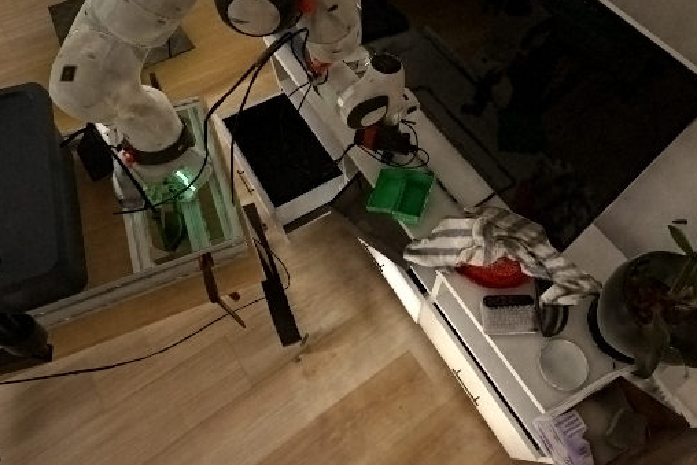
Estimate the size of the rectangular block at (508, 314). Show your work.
Actual size: about 13.5 cm
Edge pixels: (481, 315), (536, 313)
Size in pixels = sqrt((536 - 481)^2 + (315 - 313)^2) = 55 px
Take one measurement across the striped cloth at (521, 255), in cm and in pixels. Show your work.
Actual size: about 40.3 cm
Edge pixels: (434, 228), (592, 277)
Size in pixels = sqrt((592 - 434)^2 + (277 - 228)^2) = 165 px
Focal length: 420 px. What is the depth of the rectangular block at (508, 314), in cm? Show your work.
Depth = focal length * actual size / size in pixels = 420 * 13.5 / 55 = 103.1 cm
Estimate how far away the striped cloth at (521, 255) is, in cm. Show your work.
Depth = focal length * actual size / size in pixels = 420 * 40.3 / 165 = 102.6 cm
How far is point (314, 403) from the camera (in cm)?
150.7
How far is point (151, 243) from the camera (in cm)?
98.2
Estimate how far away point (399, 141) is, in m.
1.05
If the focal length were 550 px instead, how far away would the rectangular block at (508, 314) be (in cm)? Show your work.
Depth = focal length * actual size / size in pixels = 550 * 13.5 / 55 = 135.0 cm
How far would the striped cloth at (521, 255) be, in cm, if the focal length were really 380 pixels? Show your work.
Depth = focal length * actual size / size in pixels = 380 * 40.3 / 165 = 92.8 cm
